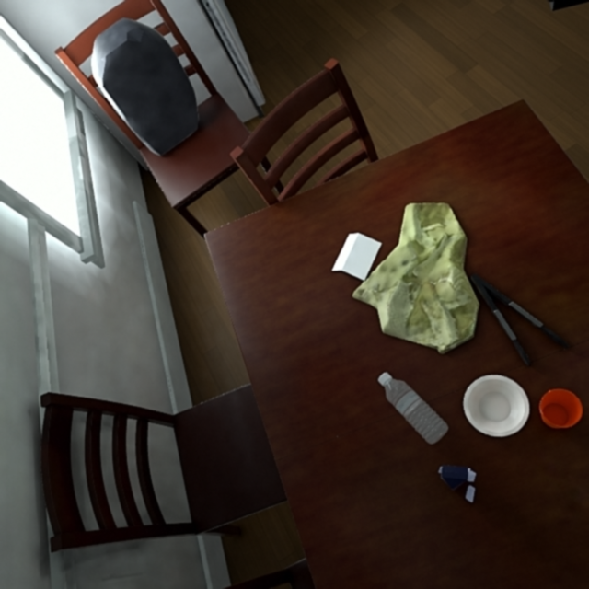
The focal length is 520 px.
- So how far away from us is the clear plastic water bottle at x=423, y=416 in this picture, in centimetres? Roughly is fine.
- 119cm
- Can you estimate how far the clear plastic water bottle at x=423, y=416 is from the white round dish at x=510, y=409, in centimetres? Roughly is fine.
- 20cm
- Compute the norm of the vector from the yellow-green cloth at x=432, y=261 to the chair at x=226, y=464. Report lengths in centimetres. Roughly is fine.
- 90cm
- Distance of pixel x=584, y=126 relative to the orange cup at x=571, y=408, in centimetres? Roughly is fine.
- 160cm
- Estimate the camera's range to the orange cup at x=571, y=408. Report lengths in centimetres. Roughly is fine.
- 113cm
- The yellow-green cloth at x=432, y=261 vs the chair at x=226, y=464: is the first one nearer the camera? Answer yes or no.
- yes
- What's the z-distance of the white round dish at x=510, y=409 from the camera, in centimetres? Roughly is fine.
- 119cm
